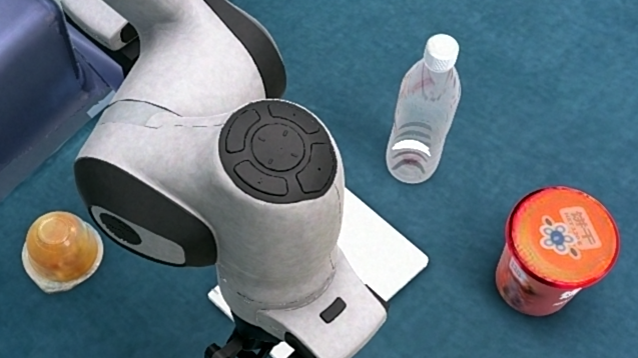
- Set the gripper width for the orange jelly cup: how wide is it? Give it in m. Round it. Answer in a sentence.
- The breadth of the orange jelly cup is about 0.09 m.
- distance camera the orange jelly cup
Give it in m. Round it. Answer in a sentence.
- From the lens, the orange jelly cup is about 0.96 m away.
